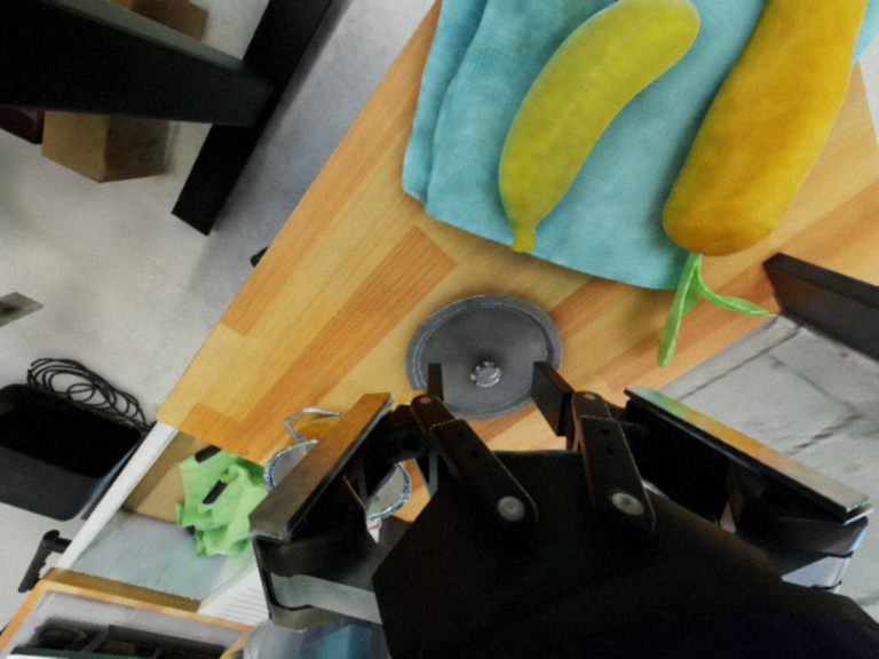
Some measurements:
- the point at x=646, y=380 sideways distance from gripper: right: 11.8 cm
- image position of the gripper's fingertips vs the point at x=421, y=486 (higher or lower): higher
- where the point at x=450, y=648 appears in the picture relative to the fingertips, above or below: below
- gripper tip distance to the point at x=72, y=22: 39.9 cm
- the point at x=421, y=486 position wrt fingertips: left: 3.9 cm, down: 13.5 cm and forward: 6.2 cm
